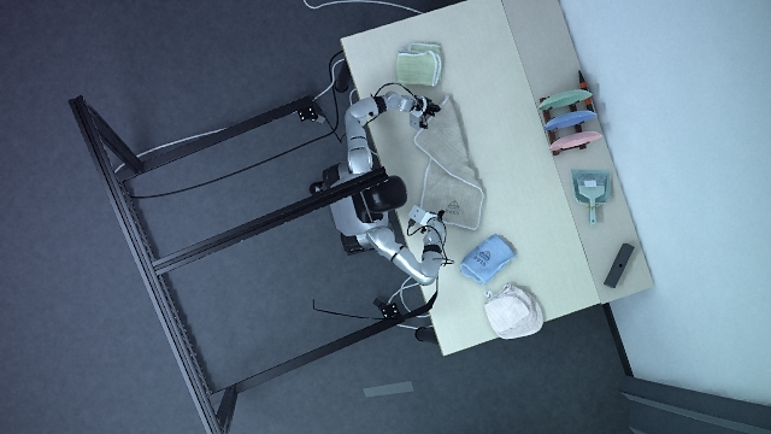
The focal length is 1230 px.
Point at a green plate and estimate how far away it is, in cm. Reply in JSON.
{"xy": [570, 95], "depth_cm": 429.1}
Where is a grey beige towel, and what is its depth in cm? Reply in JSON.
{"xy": [448, 160], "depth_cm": 442.4}
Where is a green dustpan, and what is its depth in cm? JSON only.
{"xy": [599, 180], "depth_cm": 447.3}
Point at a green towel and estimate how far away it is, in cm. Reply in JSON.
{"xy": [418, 57], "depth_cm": 440.7}
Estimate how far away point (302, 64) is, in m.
5.19
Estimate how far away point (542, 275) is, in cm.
445.0
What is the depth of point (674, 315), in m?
4.41
